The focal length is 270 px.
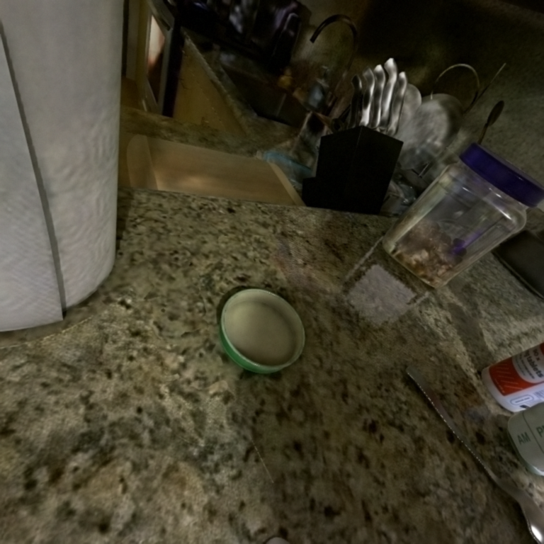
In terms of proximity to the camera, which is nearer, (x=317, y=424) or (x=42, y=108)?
(x=42, y=108)

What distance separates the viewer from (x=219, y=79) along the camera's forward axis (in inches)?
41.48

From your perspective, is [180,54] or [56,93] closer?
[56,93]

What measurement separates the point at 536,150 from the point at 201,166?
35.61 inches

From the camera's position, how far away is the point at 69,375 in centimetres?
16.2

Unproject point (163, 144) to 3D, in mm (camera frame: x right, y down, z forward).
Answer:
(-218, -255, 544)

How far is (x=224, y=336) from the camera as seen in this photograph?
202 mm

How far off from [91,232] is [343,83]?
1.498m

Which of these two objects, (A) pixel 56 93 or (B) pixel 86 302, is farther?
(B) pixel 86 302

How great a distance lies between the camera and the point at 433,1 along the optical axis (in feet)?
3.116

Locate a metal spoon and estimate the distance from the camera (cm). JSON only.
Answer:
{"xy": [522, 496], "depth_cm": 22.2}

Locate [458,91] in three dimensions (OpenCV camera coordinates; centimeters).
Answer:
(61.7, -59.9, 89.9)

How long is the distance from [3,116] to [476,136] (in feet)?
3.726

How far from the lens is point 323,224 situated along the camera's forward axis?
409 mm

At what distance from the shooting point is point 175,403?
17.5 centimetres

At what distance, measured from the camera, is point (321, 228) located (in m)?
0.399

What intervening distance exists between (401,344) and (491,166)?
0.239 meters

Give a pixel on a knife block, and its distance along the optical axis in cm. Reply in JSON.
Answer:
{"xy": [353, 168], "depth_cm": 52.9}

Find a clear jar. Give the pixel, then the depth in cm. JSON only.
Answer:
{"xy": [437, 248], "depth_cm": 38.3}

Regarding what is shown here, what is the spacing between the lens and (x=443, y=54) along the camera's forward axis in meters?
0.932
